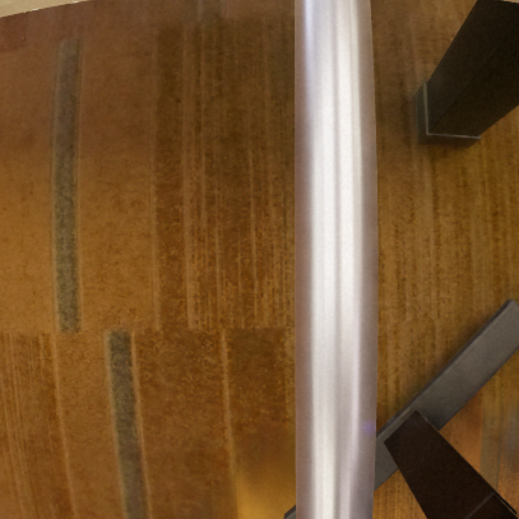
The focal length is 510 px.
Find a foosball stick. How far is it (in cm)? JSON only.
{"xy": [329, 299], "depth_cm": 8.8}
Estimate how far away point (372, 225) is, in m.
0.091
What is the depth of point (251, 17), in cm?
90.4
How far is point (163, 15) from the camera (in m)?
0.902
